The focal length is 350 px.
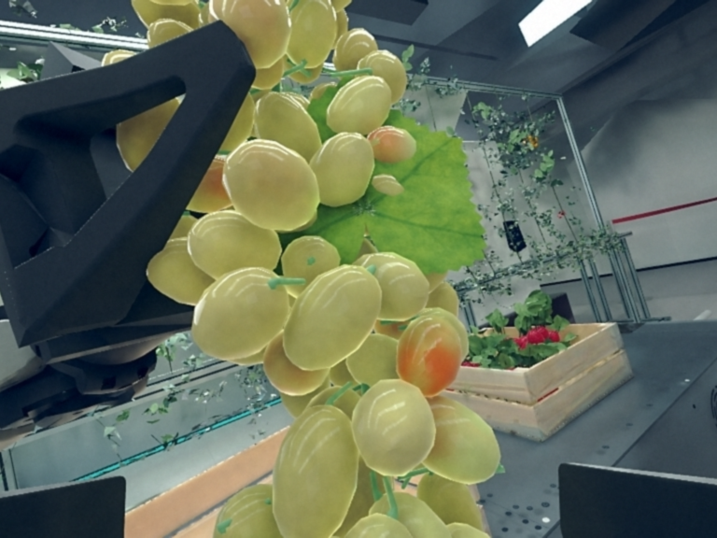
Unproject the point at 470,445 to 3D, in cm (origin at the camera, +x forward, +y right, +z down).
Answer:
(8.6, 2.7, 4.3)

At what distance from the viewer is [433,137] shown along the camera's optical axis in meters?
0.123

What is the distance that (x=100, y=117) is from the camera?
91 mm

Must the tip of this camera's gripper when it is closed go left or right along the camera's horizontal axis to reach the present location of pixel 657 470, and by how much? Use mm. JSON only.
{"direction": "right", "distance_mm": 551}

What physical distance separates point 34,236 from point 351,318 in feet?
0.277

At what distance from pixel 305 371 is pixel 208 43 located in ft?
0.253

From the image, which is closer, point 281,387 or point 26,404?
point 281,387

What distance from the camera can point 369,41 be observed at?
142 millimetres

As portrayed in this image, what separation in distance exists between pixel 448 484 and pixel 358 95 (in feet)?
0.416

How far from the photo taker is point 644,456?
25.34 inches

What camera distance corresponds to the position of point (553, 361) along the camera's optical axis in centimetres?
77.0

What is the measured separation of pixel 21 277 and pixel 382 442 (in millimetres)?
90

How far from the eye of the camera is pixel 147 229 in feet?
0.269

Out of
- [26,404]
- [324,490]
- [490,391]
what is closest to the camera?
[324,490]

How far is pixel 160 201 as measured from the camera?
3.11 inches

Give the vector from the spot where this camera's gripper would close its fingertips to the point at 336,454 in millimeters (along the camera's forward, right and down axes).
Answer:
(3, -1, -9)

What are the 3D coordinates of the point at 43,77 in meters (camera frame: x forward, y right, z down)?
(0.153, -0.140, -0.085)

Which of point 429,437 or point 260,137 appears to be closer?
point 429,437

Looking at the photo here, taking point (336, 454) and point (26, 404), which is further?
point (26, 404)

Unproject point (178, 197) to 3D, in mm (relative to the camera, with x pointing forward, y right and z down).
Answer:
(82, -42, -17)

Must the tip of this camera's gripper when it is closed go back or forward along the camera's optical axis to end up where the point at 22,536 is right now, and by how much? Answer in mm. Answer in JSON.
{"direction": "back", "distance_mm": 23}

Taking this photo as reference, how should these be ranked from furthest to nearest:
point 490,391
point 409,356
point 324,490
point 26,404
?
point 490,391, point 26,404, point 409,356, point 324,490

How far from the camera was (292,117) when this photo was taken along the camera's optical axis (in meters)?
0.103

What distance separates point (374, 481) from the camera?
0.300 feet

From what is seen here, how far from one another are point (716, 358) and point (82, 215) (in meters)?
1.263

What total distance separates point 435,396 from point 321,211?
62mm

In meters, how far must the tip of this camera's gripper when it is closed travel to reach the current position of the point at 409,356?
0.038
